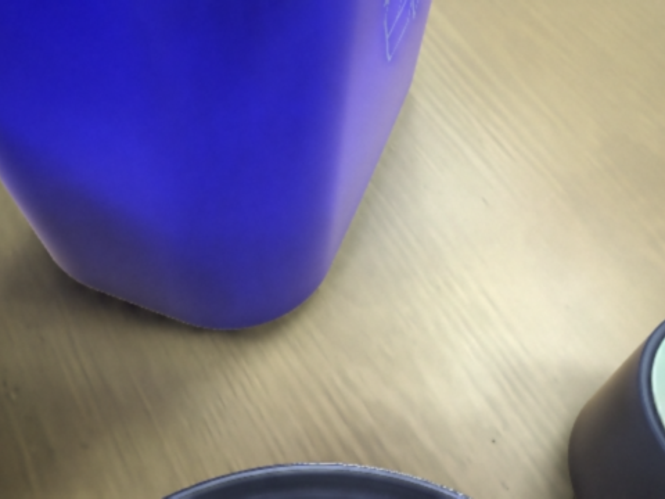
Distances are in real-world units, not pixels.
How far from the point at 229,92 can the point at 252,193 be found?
0.05 m

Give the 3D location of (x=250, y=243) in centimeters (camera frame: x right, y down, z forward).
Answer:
(-3.2, -0.2, 30.5)

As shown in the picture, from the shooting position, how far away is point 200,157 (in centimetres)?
25.5

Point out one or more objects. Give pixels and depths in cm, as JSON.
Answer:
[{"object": "dark grey cup", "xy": [622, 445], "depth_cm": 29.0}]

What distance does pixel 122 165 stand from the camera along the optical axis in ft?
0.89

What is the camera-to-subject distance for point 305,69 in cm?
23.6

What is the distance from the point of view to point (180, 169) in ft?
0.86

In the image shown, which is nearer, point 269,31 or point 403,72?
point 269,31

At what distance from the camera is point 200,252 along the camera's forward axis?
30.8cm

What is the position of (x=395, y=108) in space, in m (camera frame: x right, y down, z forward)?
(0.034, -0.076, 0.423)

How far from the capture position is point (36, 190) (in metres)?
0.31

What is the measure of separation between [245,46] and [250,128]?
0.04 meters

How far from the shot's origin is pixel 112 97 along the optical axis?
0.24 m

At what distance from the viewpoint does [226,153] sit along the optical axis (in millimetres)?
254

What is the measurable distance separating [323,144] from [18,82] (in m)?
0.10

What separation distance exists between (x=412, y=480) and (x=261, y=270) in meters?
0.15

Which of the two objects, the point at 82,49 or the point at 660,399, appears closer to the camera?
the point at 82,49

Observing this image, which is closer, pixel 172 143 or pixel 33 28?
pixel 33 28
